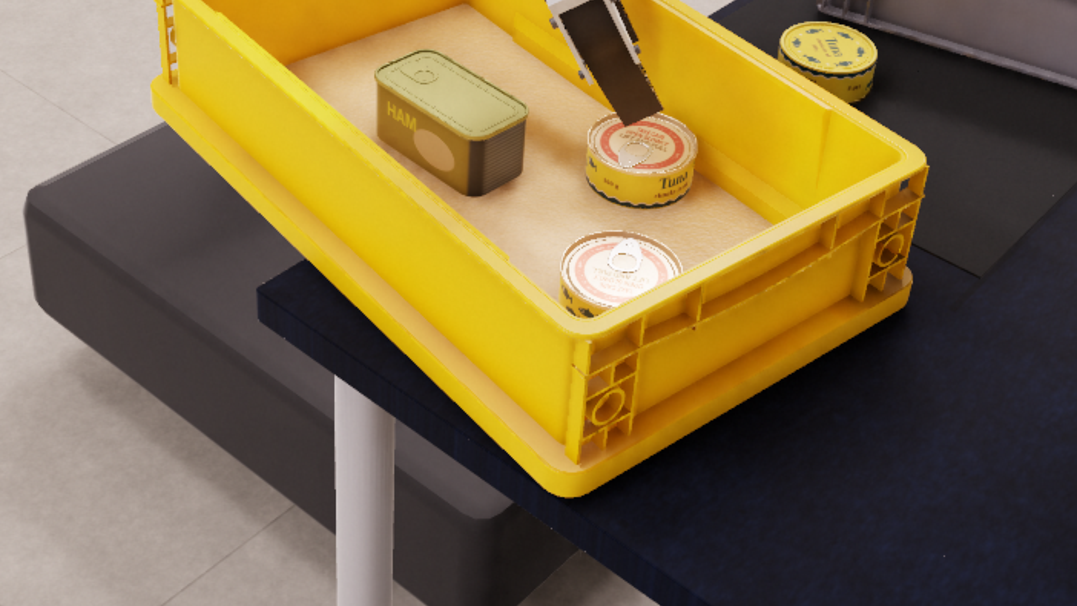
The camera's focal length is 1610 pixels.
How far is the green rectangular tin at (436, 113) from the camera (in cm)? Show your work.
Real size ≈ 11.8 cm
Endpoints: (374, 74), (523, 167)
Apparent size = sqrt((523 - 374)^2 + (167 - 74)^2) = 176 px
Depth = focal length * real size / apparent size = 1610 * 11.8 / 176 = 107.9 cm
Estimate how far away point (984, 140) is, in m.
1.155
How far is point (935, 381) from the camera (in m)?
0.944
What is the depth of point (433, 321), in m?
0.923
